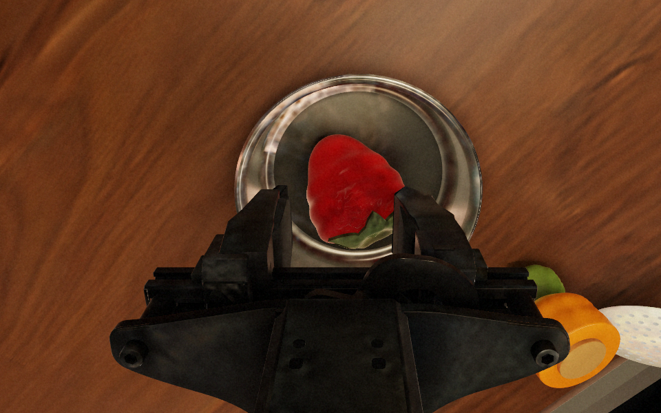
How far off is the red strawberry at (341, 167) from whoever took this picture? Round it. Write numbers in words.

nineteen centimetres

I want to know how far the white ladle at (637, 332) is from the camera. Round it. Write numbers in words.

twenty-two centimetres

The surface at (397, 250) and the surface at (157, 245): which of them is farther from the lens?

the surface at (157, 245)

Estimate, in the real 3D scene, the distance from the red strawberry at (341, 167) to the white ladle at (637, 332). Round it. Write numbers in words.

fifteen centimetres

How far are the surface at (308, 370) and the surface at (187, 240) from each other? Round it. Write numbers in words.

sixteen centimetres

